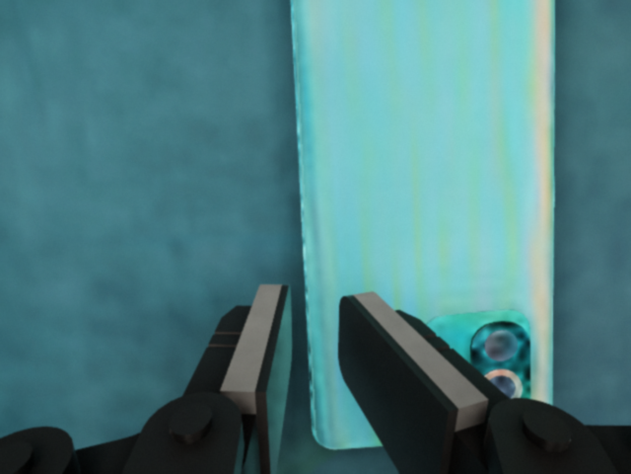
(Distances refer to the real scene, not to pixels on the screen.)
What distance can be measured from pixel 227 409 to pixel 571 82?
0.386 feet

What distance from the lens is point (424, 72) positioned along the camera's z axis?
9.4cm

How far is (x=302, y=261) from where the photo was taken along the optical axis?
110mm

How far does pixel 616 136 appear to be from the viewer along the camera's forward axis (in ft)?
0.342

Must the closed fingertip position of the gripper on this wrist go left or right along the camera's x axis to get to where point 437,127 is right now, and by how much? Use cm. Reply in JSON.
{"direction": "right", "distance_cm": 3.0}

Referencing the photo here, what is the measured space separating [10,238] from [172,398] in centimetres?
6.8

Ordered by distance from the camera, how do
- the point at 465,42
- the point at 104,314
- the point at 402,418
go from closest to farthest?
1. the point at 402,418
2. the point at 465,42
3. the point at 104,314

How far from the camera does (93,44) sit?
10.2 cm

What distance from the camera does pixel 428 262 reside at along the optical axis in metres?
0.101

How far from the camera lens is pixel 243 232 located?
10.9cm

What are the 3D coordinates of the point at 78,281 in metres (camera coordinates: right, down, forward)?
(-0.072, 0.014, 0.112)

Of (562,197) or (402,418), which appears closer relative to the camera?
(402,418)

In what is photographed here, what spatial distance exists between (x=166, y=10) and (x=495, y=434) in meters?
0.119

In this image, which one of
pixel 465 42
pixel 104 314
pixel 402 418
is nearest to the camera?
pixel 402 418

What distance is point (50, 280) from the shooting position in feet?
0.368

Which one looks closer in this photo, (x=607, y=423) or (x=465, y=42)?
(x=465, y=42)

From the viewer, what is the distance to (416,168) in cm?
9.7

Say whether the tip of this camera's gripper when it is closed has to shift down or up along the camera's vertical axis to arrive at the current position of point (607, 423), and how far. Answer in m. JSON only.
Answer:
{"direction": "down", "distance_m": 0.036}

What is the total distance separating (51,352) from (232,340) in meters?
0.082

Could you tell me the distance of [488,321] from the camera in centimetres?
10.3

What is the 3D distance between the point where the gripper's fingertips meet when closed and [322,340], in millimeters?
22

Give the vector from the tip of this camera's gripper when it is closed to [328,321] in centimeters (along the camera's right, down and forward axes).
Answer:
(0.2, 0.1, 2.0)

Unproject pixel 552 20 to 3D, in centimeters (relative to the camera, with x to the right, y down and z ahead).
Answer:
(5.9, -5.4, 9.3)

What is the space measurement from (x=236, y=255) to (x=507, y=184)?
3.06 inches

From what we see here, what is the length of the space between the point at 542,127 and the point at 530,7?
1.15 inches

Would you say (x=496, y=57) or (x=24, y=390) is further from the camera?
(x=24, y=390)

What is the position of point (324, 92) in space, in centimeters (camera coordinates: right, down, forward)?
(0.2, -3.7, 9.5)
